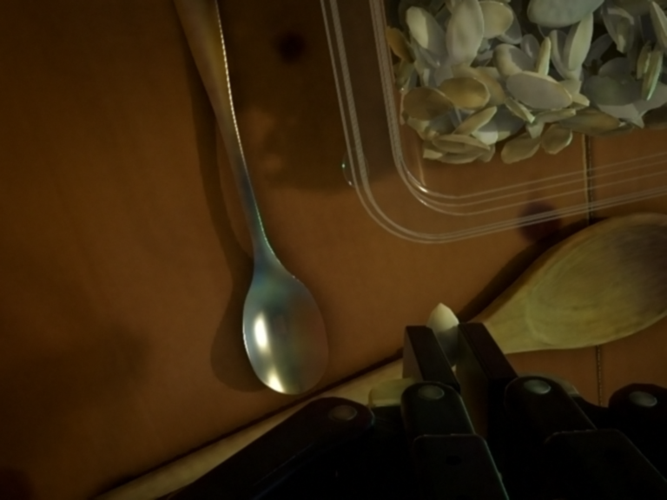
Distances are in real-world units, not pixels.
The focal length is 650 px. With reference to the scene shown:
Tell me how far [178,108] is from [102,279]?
0.246 ft

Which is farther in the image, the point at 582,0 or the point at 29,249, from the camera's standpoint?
the point at 29,249

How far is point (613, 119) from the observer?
195 millimetres

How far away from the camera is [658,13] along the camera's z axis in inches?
7.15

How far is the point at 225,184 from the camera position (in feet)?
0.795

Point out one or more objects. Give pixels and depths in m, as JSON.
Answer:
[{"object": "metal spoon", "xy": [280, 303], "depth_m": 0.263}]

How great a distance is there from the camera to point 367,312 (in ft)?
0.892

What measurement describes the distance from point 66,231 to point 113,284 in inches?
1.07

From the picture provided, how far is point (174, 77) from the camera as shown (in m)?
0.225

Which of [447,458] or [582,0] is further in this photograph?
[582,0]

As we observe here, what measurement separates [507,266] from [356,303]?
0.213 ft

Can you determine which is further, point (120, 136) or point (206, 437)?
point (206, 437)

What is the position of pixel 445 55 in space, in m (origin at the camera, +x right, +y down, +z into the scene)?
(0.033, -0.057, 0.190)

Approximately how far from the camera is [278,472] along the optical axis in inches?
4.07

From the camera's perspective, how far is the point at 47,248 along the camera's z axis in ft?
0.805

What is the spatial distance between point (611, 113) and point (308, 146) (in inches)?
4.07

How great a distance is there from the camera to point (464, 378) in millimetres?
162

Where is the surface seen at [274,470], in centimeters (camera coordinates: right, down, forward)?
(-0.9, 3.5, 10.4)
